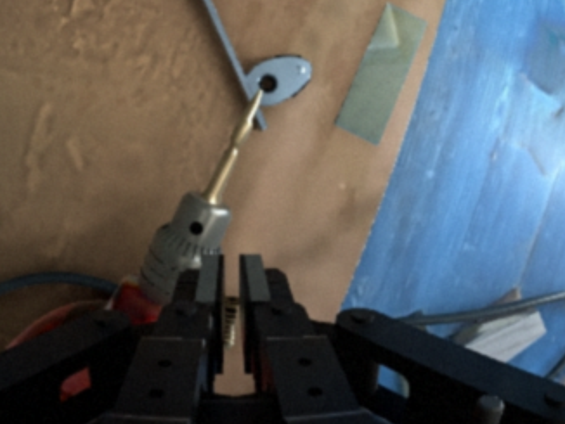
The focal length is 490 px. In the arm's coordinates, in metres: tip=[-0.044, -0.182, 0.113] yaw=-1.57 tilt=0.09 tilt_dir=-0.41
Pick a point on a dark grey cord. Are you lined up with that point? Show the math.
Dark grey cord: pixel (427, 321)
Going straight down, the gripper lands at: (224, 227)
Error right in the picture ~ 0.117 m
Error up in the picture ~ -0.062 m
Picture right, in the arm's axes = (cos(yaw), sin(yaw)) = (cos(-1.57), sin(-1.57)) = (0.001, -1.000)
Picture up, in the arm's axes = (-sin(yaw), cos(yaw)) = (1.000, 0.001)
Move = error right * picture right + error up * picture up = 0.117 * (0.001, -1.000) + (-0.062) * (1.000, 0.001) = (-0.062, -0.117) m
Target = tip + move = (-0.044, -0.182) + (-0.062, -0.117) = (-0.106, -0.299) m
Distance to move = sqrt((-0.062)**2 + (-0.117)**2) = 0.132 m
Lined up (within 0.02 m)? 0.132 >= 0.02, so no
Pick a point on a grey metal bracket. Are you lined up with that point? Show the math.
Grey metal bracket: pixel (298, 68)
Going straight down, the gripper lands at: (224, 227)
Error right in the picture ~ 0.035 m
Error up in the picture ~ 0.077 m
Picture right, in the arm's axes = (cos(yaw), sin(yaw)) = (cos(-1.57), sin(-1.57)) = (0.001, -1.000)
Picture up, in the arm's axes = (-sin(yaw), cos(yaw)) = (1.000, 0.001)
Move = error right * picture right + error up * picture up = 0.035 * (0.001, -1.000) + 0.077 * (1.000, 0.001) = (0.077, -0.035) m
Target = tip + move = (-0.044, -0.182) + (0.077, -0.035) = (0.033, -0.217) m
Distance to move = sqrt(0.077**2 + (-0.035)**2) = 0.085 m
Lined up (within 0.02 m)? 0.085 >= 0.02, so no
